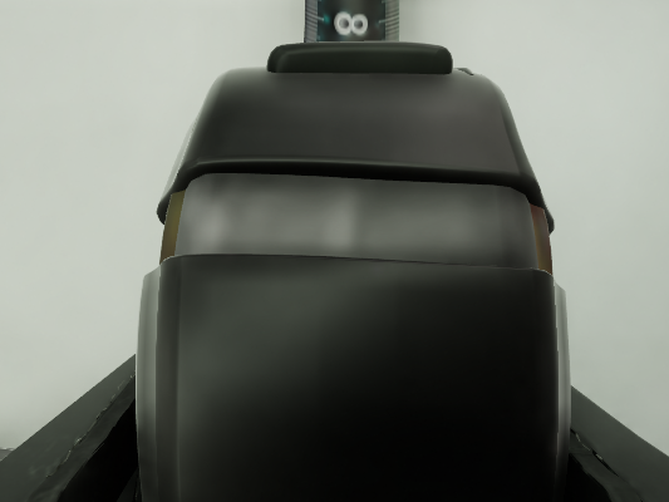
| pixel (x=654, y=215) z distance from camera | 17.1 cm |
| viewer distance to pixel (x=379, y=59) | 7.3 cm |
| 3D dist pixel (x=496, y=133) to pixel (x=359, y=166) | 1.6 cm |
| pixel (x=496, y=133) camera distance | 6.5 cm |
